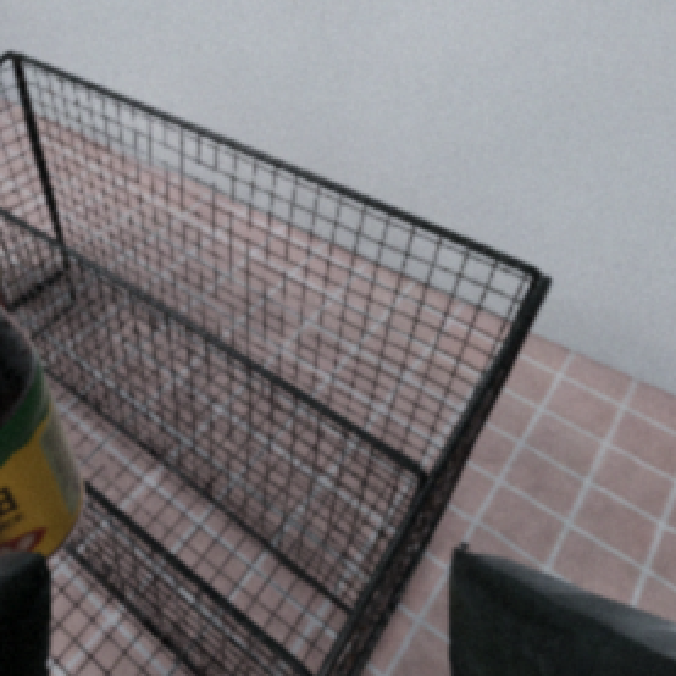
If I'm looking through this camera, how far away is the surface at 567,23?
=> Roughly 41.5 cm
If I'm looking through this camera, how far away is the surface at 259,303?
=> Roughly 58.1 cm
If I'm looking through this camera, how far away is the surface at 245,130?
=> Roughly 60.1 cm
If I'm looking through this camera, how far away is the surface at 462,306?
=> Roughly 60.5 cm
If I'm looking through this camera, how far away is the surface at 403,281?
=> Roughly 61.8 cm
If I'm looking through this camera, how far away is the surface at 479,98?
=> Roughly 47.4 cm
